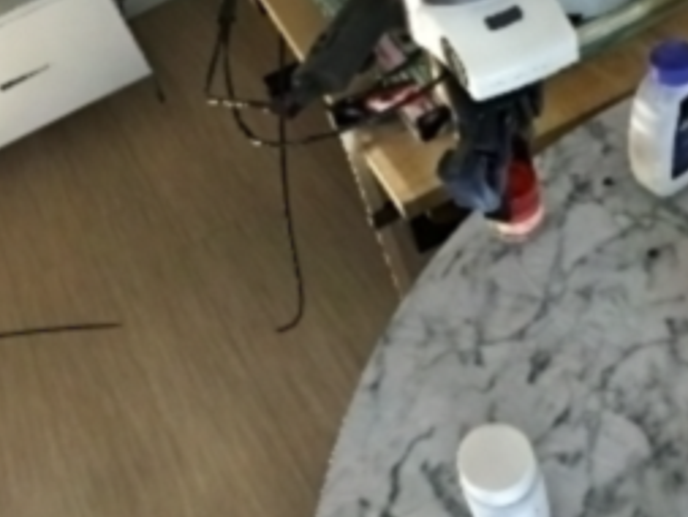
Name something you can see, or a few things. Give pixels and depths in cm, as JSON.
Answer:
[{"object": "white bottle", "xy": [673, 140], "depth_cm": 64.7}]

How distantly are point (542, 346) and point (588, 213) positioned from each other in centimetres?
14.2

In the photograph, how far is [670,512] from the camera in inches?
21.50

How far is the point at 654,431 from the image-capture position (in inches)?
22.94

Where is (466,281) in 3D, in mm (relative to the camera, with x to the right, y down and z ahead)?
(107, 20, 708)

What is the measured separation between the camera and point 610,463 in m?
0.58

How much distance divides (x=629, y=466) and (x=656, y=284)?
159 mm

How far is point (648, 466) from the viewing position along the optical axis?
0.57 m

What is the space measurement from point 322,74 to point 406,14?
63mm

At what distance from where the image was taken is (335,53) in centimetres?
50.8

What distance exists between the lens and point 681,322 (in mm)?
628

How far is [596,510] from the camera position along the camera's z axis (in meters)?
0.56

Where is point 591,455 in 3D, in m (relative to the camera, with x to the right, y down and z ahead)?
(0.177, 0.141, 0.585)

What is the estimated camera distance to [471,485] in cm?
49.4

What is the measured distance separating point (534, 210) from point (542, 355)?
0.374 ft

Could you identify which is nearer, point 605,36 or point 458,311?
point 458,311
